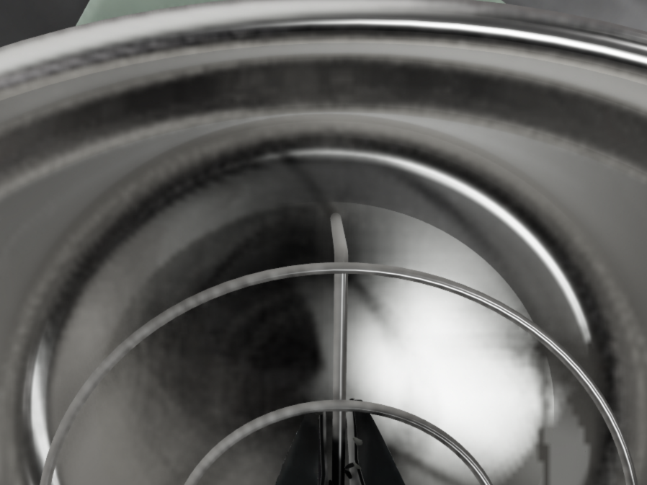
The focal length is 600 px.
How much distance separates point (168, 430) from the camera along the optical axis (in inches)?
5.39

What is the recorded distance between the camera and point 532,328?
0.325ft

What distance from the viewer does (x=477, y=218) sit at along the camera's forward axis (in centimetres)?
12.7

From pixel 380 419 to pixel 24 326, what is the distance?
0.08m

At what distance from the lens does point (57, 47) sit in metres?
0.04

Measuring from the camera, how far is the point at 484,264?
0.423ft

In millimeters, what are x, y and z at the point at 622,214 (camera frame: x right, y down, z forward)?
(44, -4, 89)

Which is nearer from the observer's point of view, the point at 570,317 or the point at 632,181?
the point at 632,181

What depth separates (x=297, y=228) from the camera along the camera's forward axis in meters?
0.13

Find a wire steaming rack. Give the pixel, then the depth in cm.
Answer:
(339, 375), 10.2 cm

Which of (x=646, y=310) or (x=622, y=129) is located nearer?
(x=622, y=129)

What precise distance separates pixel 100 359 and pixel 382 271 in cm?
7.3

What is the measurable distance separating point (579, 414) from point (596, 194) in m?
0.07

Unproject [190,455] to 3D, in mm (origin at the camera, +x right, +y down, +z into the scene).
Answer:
(-31, 49, 138)

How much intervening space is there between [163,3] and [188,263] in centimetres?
5.3

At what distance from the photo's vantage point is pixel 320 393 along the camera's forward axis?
0.443 feet

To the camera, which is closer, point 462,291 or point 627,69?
point 627,69

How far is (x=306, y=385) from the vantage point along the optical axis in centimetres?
13.5
